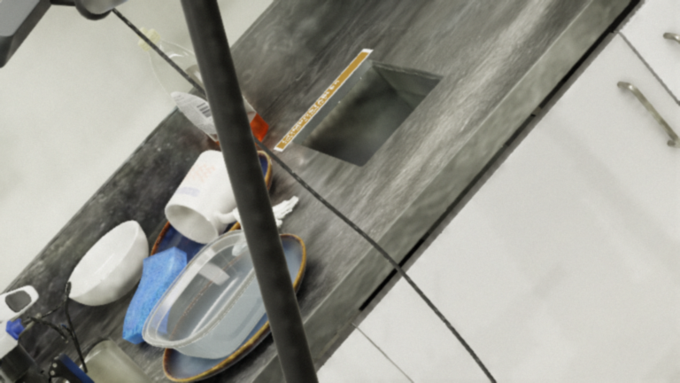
The z-distance from the camera to the small white bowl at (112, 275) is 218 cm.
From the lens, the clear container at (226, 318) is about 181 cm away.
The spot at pixel (563, 332) appears at a camera distance of 192 cm.
The crumpled white paper towel at (283, 211) has a depth from the camera of 203 cm.
The segment joining the crumpled white paper towel at (283, 211) and the clear container at (226, 318) has a length of 26 cm.
Measured from the camera, the spot at pixel (189, 161) is 235 cm away.
The small white bowl at (112, 275) and the spot at pixel (158, 260) sit about 12 cm from each other.
Judging by eye, the spot at pixel (431, 324) is 186 cm from the camera.
